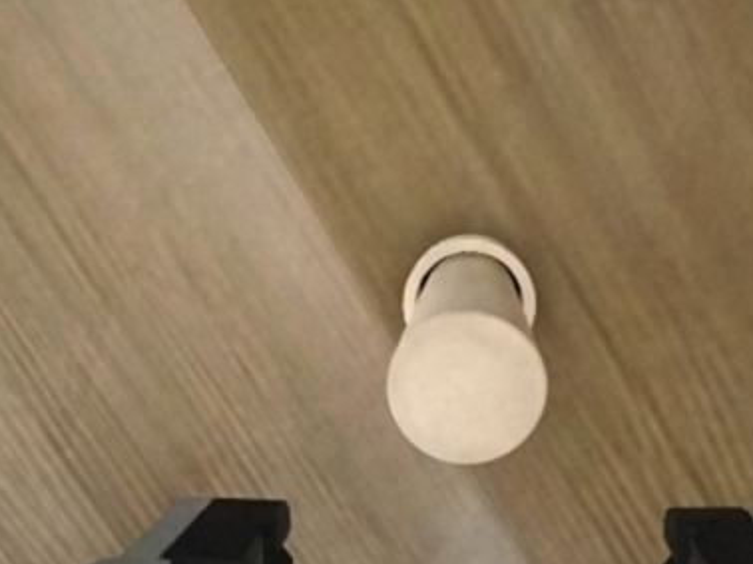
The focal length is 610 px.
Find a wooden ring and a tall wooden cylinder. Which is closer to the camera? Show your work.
Wooden ring: at (439, 250), depth ~ 18.1 cm
Tall wooden cylinder: at (469, 333), depth ~ 10.8 cm
Comparison: 10.8 < 18.1
Answer: tall wooden cylinder
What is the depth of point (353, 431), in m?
0.207
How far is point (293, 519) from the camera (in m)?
0.213
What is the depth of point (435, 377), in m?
0.110
